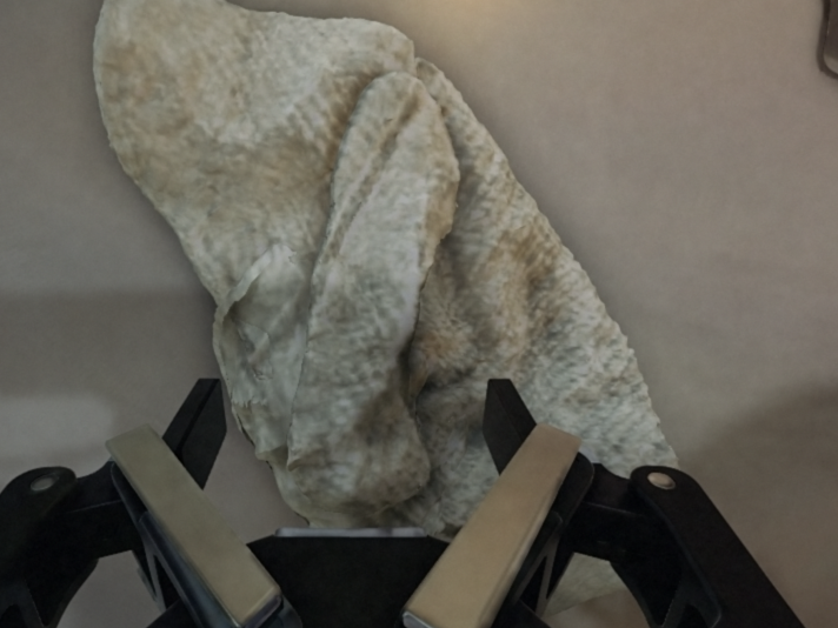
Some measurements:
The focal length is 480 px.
closer to fingertips, the spot at x=771, y=215 vs the spot at x=484, y=184: The spot at x=484, y=184
